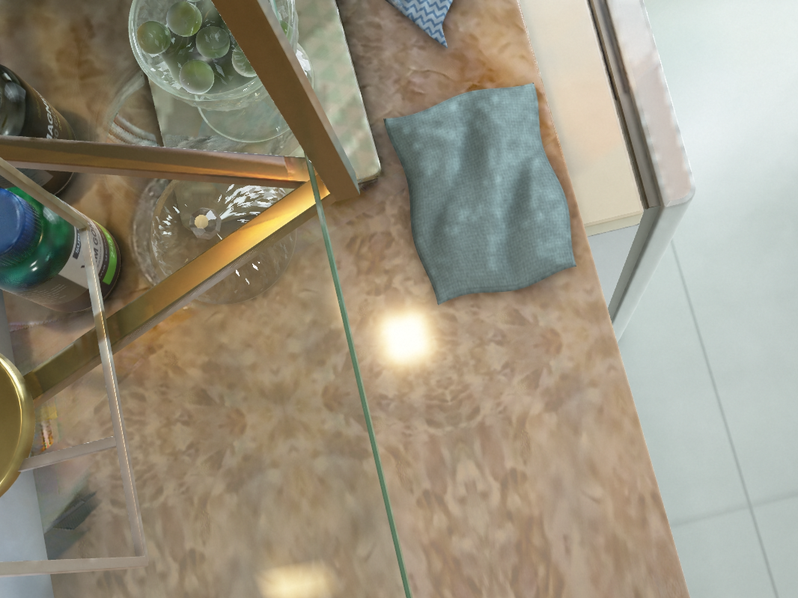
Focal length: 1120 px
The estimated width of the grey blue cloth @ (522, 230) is 11 centimetres.
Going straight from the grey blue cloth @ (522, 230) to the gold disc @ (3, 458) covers 46 centimetres.
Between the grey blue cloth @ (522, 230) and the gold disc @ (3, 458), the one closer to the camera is the gold disc.
